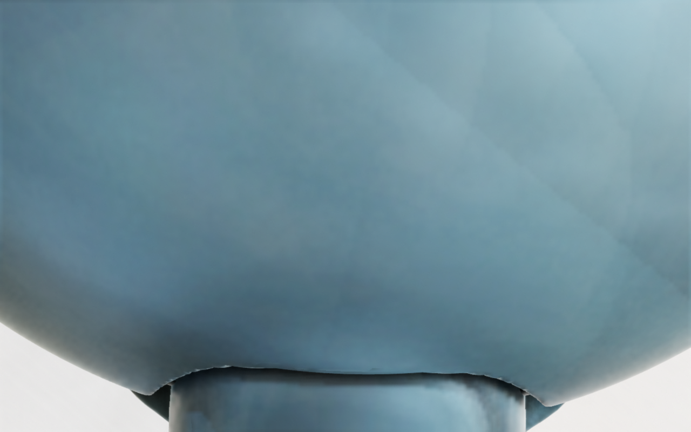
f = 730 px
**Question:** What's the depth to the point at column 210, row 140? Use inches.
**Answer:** 1.8 inches

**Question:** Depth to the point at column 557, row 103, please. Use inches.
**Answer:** 1.8 inches

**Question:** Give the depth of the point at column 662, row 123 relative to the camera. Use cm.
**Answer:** 4.7 centimetres

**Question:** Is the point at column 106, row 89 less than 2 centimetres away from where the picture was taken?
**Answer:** Nope

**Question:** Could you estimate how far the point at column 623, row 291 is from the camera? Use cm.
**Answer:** 5.2 centimetres

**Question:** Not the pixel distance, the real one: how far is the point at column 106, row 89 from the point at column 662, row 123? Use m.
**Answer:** 0.036 metres

